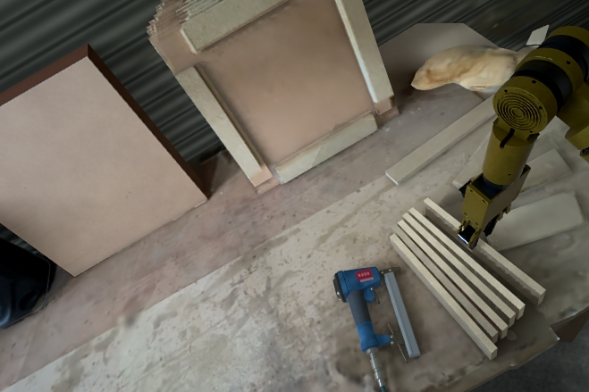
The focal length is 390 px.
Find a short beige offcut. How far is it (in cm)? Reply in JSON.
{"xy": [561, 209], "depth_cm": 78.9}
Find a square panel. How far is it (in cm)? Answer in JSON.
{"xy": [58, 196], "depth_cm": 100.3}
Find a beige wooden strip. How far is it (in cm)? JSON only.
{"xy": [486, 254], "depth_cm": 75.2}
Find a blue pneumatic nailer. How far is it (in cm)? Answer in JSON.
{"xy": [345, 285], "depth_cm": 79.8}
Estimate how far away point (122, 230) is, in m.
1.108
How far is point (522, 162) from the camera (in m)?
0.473
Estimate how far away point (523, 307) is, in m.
0.679
